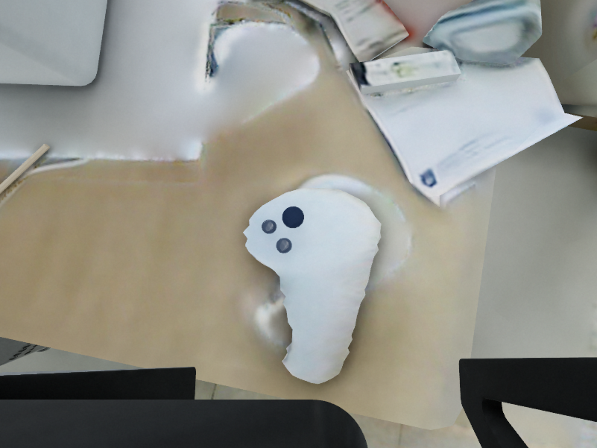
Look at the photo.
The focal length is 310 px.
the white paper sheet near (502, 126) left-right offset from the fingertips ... Right: 13.8 centimetres
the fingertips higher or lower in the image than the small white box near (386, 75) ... Lower
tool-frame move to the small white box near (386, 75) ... Right: 4.6 centimetres; up: 17.1 centimetres; forward: 11.3 centimetres
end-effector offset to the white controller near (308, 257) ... Left: 1.2 centimetres; up: 3.4 centimetres; forward: 10.0 centimetres
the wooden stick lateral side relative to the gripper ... Left
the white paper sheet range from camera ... 23.9 centimetres
